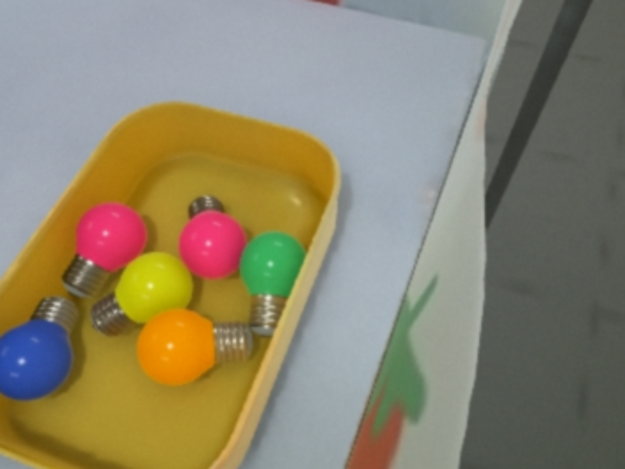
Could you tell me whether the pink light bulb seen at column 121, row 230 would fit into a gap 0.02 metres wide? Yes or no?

no

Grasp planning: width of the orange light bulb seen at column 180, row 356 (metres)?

That'd be about 0.037 metres.

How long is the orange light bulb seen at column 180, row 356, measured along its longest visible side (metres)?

0.064 metres or so.

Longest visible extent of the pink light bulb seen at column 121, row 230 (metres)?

0.062 metres.

